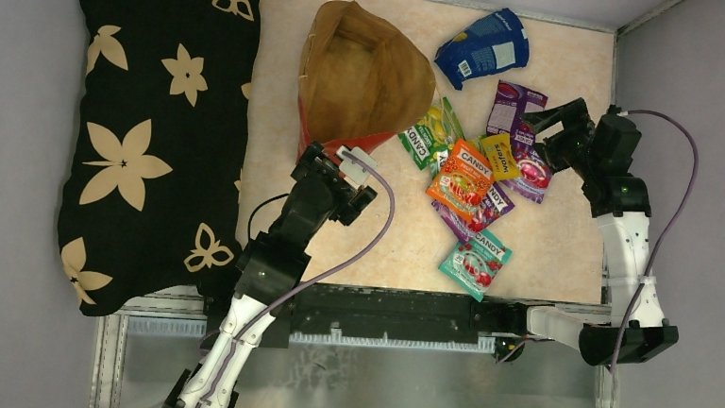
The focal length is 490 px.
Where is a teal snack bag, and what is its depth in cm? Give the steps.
Pixel: (466, 269)
Opposite edges: (458, 284), (496, 237)
Size in pixels = sqrt((496 - 458)**2 + (284 - 237)**2) = 60 px
True size ~ 15.3 cm
Distance from the camera = focal length * true size / size in pixels = 490 * 15.3 / 60 = 125.0 cm
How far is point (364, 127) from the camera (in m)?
1.123
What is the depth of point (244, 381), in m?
1.082
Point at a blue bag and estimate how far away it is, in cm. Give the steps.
Pixel: (508, 42)
Opposite edges: (470, 24), (492, 75)
Size in pixels = sqrt((492 - 470)**2 + (75 - 24)**2) = 56 px
True size ~ 14.1 cm
Distance from the camera = focal length * true size / size in pixels = 490 * 14.1 / 56 = 123.4 cm
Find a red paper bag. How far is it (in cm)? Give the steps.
Pixel: (396, 84)
Opposite edges: (297, 82), (437, 85)
Size in pixels = sqrt((437 - 297)**2 + (85 - 82)**2) = 140 px
True size ~ 27.3 cm
Distance from the camera = focal length * true size / size in pixels = 490 * 27.3 / 140 = 95.5 cm
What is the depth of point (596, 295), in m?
1.244
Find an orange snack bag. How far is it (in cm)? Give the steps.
Pixel: (465, 180)
Opposite edges: (448, 205), (480, 154)
Size in pixels = sqrt((480 - 448)**2 + (205 - 154)**2) = 60 px
True size ~ 14.9 cm
Distance from the camera = focal length * true size / size in pixels = 490 * 14.9 / 60 = 121.7 cm
